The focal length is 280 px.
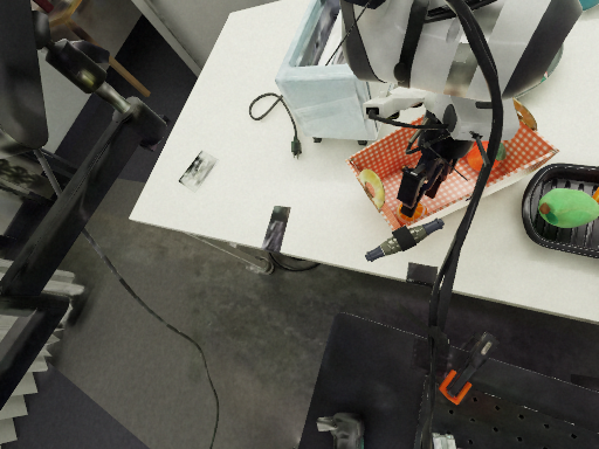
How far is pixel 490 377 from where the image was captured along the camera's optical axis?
0.392m

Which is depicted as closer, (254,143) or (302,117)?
(302,117)

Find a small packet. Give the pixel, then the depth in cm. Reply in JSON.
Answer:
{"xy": [192, 182], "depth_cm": 82.7}

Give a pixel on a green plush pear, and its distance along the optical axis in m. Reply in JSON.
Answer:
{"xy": [576, 211], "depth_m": 0.395}

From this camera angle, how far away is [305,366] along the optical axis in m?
1.268

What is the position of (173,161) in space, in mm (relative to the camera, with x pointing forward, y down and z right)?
(909, -204, -410)

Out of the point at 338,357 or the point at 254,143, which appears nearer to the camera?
the point at 338,357

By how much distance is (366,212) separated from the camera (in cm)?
59.2

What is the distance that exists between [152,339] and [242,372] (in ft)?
2.136

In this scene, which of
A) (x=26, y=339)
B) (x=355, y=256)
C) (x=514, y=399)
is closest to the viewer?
(x=26, y=339)

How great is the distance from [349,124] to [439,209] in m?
0.268

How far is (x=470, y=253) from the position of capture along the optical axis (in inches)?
19.28

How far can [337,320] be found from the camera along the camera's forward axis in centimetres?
49.8

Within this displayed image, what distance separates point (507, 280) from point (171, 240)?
187.6 cm

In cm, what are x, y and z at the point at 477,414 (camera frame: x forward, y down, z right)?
(37.2, 25.4, 23.8)

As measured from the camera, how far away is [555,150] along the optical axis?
1.343ft

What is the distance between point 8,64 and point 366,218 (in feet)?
1.745

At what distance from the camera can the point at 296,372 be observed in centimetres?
127.3

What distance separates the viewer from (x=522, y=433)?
0.350 metres
